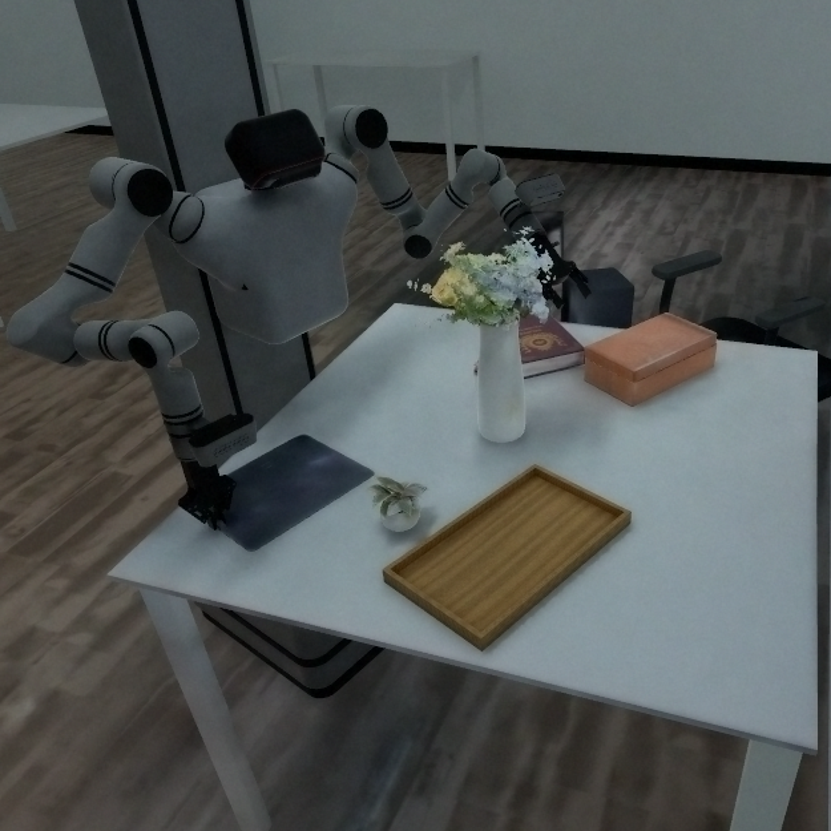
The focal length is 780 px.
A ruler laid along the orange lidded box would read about 0.28 m.
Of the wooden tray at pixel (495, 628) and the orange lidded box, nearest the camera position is the wooden tray.
